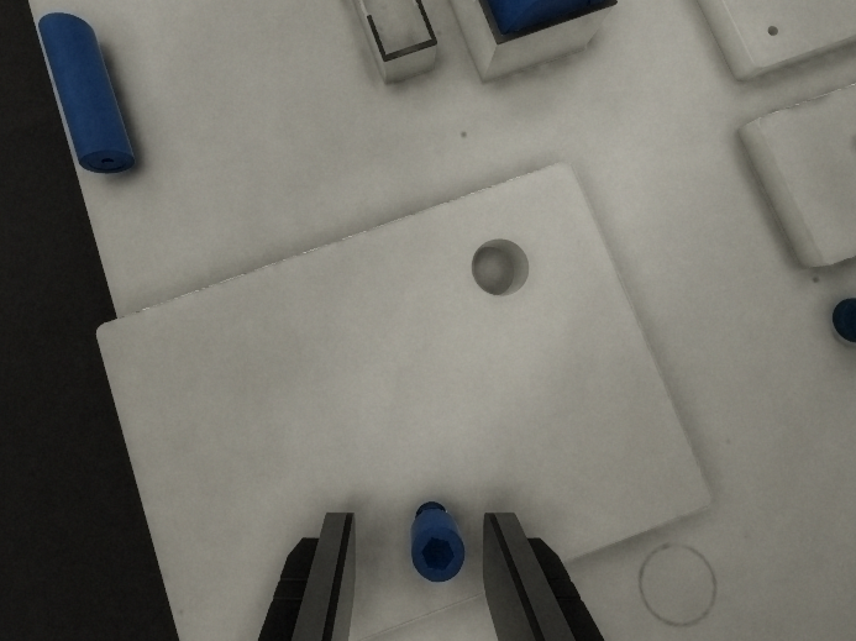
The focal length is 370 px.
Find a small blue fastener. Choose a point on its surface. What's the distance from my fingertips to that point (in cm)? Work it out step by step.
Where the fingertips would meet: at (421, 565), depth ≈ 8.8 cm
Small blue fastener: at (444, 544), depth ≈ 9.4 cm
Ahead = object depth − fingertip depth = 9.4 − 8.8 = 0.6 cm
Right of the fingertips ≈ 0.6 cm
Down from the fingertips ≈ -0.1 cm
Straight-line distance = √(ahead² + right² + down²) = √(0.6² + 0.6² + (-0.1)²) = 0.9 cm
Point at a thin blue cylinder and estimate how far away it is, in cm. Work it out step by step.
Location: (96, 124)
Opposite edges: (62, 12), (110, 172)
Apparent size = √((110 − 62)² + (172 − 12)²) = 167 px
True size ≈ 5.2 cm
Distance = focal length × true size ÷ apparent size = 370 × 5.2 ÷ 167 = 11.5 cm
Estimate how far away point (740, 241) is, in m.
0.12
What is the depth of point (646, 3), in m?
0.13
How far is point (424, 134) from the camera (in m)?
0.13
